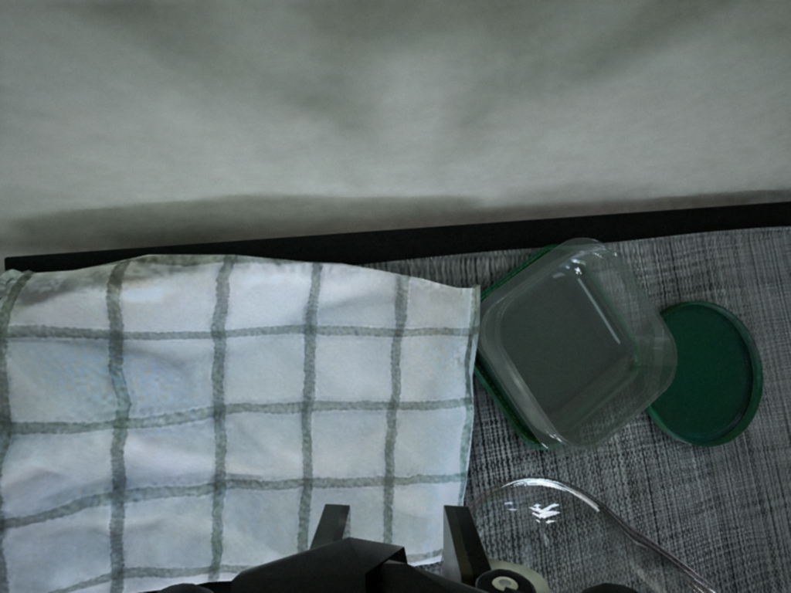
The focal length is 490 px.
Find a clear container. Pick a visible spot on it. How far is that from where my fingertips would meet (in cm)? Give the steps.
Where the fingertips would meet: pixel (397, 538), depth ≈ 14.1 cm
Clear container: pixel (531, 333), depth ≈ 26.3 cm
Ahead = object depth - fingertip depth = 26.3 - 14.1 = 12.2 cm
Right of the fingertips ≈ 7.3 cm
Down from the fingertips ≈ -5.1 cm
Distance = √(ahead² + right² + down²) = √(12.2² + 7.3² + (-5.1)²) = 15.1 cm
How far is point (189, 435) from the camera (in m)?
0.203
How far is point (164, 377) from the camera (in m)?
0.204
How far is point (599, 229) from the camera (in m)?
0.291
